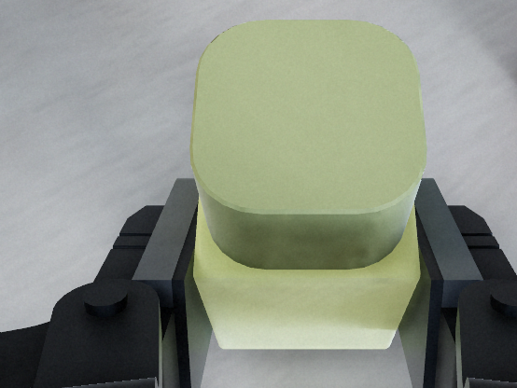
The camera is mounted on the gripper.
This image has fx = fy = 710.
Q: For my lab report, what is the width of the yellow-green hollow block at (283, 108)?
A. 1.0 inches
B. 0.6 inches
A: A
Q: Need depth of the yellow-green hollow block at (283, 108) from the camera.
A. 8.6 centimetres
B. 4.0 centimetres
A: A
